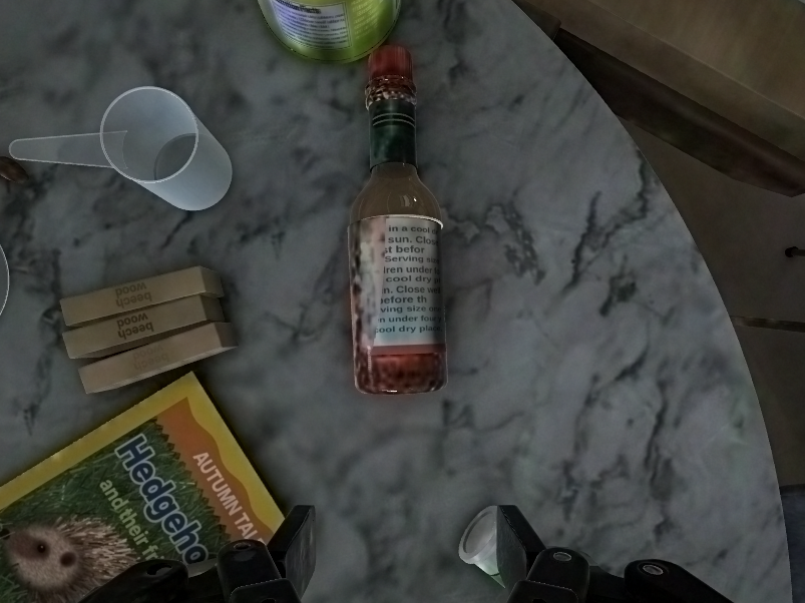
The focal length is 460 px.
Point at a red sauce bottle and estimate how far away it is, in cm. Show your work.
Pixel: (388, 269)
Edge pixels: (390, 75), (400, 394)
Span in pixels = √((400 - 390)² + (394 - 75)²) = 319 px
Actual span ≈ 16.2 cm
Distance from the camera = focal length · actual span / span in pixels = 460 · 16.2 / 319 = 23.4 cm
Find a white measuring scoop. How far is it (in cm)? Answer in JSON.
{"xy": [139, 128], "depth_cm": 24.2}
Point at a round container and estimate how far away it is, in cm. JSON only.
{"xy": [317, 3], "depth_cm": 22.2}
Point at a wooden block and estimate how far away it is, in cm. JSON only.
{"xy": [209, 285], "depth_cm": 24.8}
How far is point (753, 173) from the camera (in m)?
0.392
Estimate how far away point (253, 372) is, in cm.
26.8
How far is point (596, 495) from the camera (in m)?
0.273
